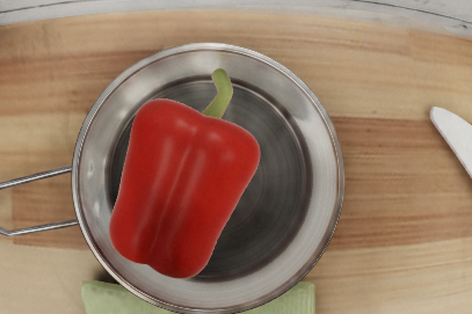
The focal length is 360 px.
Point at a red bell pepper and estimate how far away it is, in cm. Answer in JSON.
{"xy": [187, 172], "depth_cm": 10.3}
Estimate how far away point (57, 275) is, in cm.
14.4
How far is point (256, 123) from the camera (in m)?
0.150
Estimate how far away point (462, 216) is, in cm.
15.5
